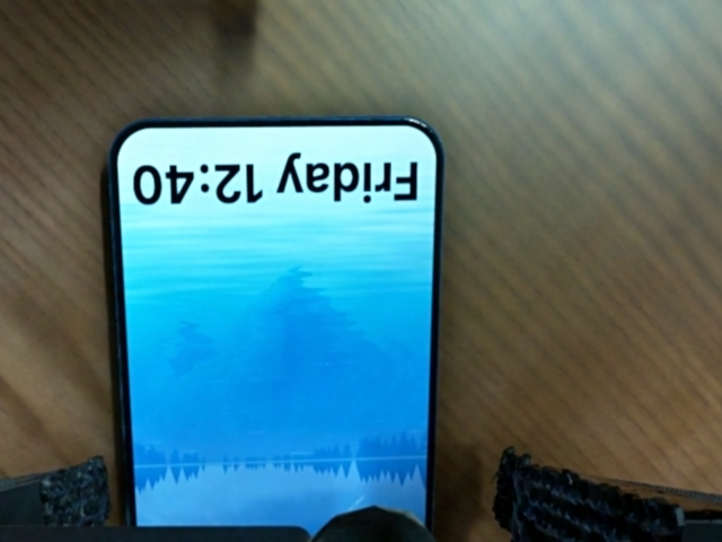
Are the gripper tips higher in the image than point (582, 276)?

No.

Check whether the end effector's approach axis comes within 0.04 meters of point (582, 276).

no

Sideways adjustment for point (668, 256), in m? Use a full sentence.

In the left-right direction, point (668, 256) is displaced from the claw by 0.089 meters to the right.

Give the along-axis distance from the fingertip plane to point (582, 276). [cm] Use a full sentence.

Depth-wise, along the approach, point (582, 276) lies in front of the fingers by 1.4 centimeters.

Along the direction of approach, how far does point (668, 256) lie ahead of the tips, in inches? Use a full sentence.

Projected onto the approach axis, the distance from the fingertips to point (668, 256) comes to 0.6 inches.

